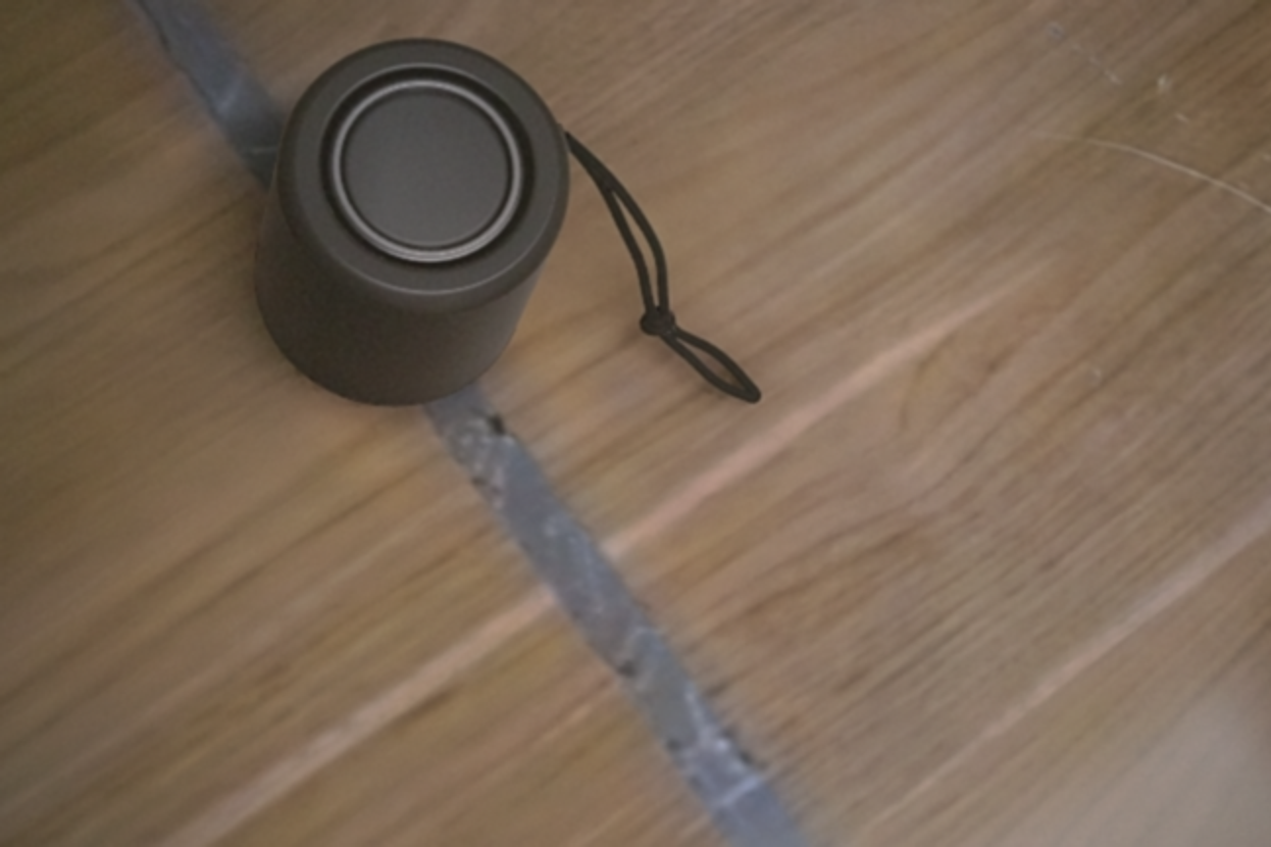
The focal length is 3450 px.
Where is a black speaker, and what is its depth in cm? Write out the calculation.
Location: (393, 202)
Opposite edges: (276, 162), (537, 282)
Size in the image = sqrt((537 - 276)**2 + (282 - 162)**2) = 287 px
Real size ~ 7.7 cm
Distance = focal length * real size / size in the image = 3450 * 7.7 / 287 = 92.6 cm
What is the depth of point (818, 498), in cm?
102.8
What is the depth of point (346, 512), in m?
0.998
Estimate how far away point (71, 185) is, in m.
1.008
